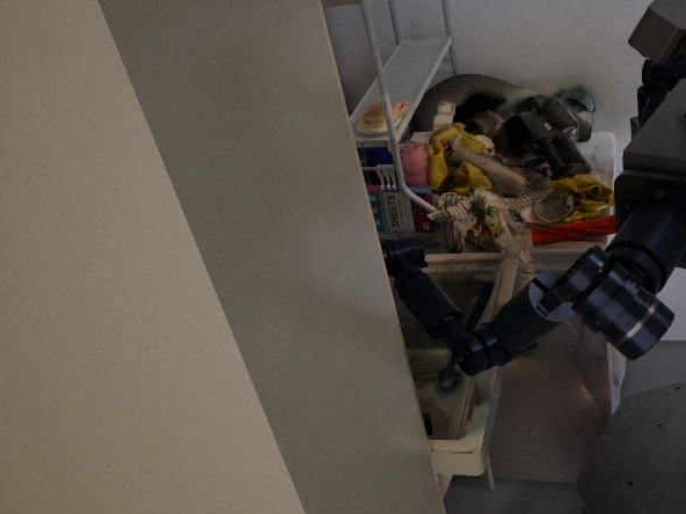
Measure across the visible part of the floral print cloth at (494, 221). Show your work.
Actual size ≈ 12.6 cm
Endpoints: (493, 248), (497, 195)
Size in pixels = sqrt((497 - 493)^2 + (248 - 195)^2) = 53 px
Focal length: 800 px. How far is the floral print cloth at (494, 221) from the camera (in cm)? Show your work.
Distance = focal length * actual size / size in pixels = 800 * 12.6 / 53 = 190.2 cm
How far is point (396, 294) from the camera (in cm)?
188.5
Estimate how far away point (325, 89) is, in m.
0.930
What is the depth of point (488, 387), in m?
1.471
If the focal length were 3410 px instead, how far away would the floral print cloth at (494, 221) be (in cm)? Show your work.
Distance = focal length * actual size / size in pixels = 3410 * 12.6 / 53 = 810.7 cm
